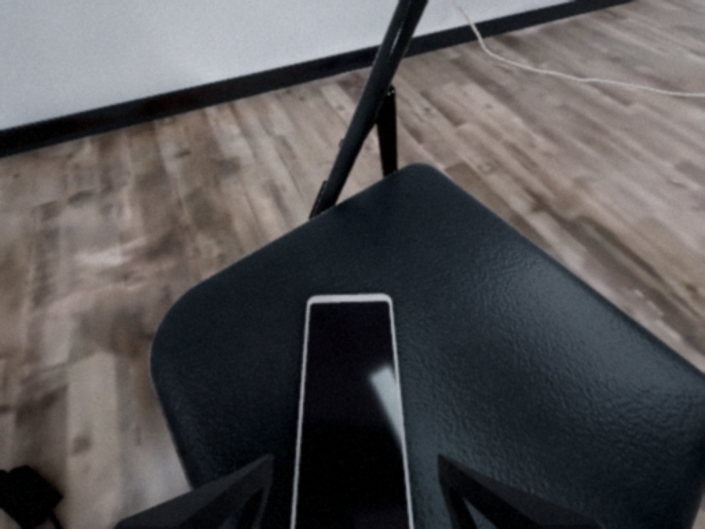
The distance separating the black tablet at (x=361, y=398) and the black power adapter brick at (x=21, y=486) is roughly 74 cm.
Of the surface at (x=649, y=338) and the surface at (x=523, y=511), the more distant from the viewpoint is the surface at (x=649, y=338).
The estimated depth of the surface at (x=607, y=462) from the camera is 18 cm.
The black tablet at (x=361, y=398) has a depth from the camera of 19 cm.
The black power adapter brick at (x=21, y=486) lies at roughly 45 cm from the camera.
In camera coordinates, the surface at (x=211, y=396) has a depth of 19 cm.
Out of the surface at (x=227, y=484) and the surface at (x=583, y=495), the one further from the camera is the surface at (x=583, y=495).
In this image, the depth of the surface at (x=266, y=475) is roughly 12 cm.
